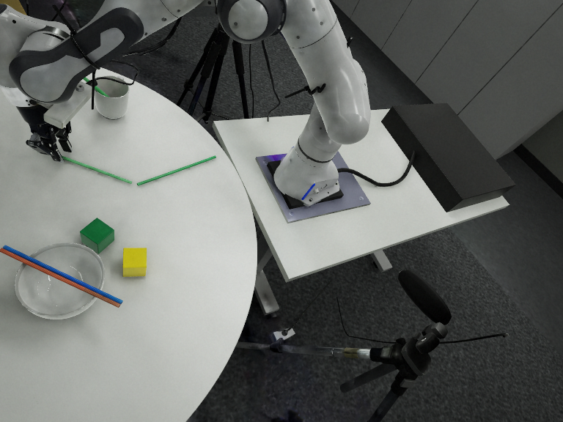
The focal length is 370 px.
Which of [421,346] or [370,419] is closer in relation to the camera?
[421,346]

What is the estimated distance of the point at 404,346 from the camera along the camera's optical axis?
0.800 meters

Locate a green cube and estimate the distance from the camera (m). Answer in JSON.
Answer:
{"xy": [96, 237], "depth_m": 0.808}

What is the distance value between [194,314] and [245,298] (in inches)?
5.05

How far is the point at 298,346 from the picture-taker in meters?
1.012

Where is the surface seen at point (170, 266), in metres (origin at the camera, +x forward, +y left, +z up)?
(0.881, 0.268, -0.133)

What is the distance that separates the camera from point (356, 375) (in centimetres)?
166.5

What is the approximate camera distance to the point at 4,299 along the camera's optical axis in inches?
28.62

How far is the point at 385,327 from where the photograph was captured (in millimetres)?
1856

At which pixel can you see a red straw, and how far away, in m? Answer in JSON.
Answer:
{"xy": [115, 303], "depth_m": 0.707}

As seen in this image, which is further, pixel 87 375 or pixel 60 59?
pixel 87 375

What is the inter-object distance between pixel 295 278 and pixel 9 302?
0.640 m

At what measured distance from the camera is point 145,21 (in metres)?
0.645

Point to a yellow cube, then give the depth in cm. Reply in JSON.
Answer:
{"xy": [135, 265], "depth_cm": 80.2}

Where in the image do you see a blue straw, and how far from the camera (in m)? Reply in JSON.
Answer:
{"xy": [70, 278], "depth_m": 0.706}

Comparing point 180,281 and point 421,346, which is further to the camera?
point 180,281

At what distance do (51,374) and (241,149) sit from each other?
30.28 inches

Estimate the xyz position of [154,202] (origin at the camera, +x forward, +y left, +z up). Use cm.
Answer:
(96.1, 33.5, 2.2)

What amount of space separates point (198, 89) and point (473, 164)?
3.556ft

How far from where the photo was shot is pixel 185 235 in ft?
3.080

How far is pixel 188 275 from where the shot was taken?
2.900ft
